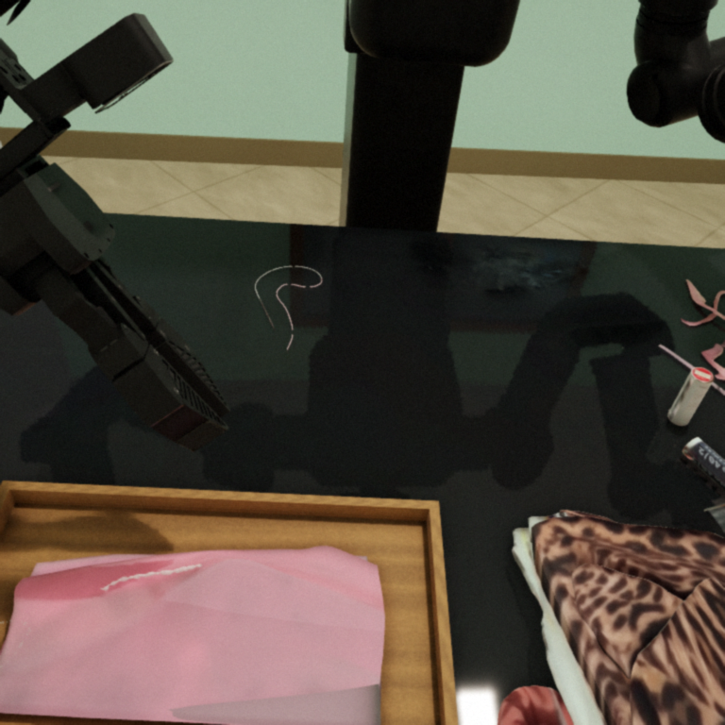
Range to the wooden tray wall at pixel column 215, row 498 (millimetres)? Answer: 548 mm
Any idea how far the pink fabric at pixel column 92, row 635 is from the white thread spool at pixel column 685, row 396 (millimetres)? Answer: 531 mm
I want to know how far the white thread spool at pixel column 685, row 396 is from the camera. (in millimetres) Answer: 652 mm
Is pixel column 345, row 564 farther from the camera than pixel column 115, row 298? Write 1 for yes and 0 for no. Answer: 1
